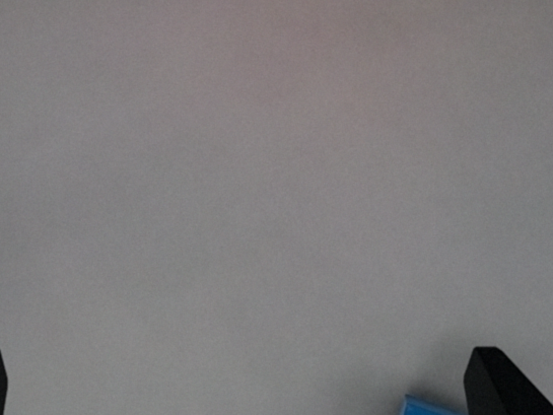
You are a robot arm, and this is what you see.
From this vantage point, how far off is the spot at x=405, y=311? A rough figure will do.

It's roughly 36 cm from the lens.

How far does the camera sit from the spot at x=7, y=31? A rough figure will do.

About 42 cm from the camera.

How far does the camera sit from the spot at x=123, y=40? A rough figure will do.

Looks like 41 cm.

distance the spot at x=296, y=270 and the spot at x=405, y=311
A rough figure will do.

Looks like 6 cm.

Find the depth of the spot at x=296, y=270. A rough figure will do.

That's 37 cm.

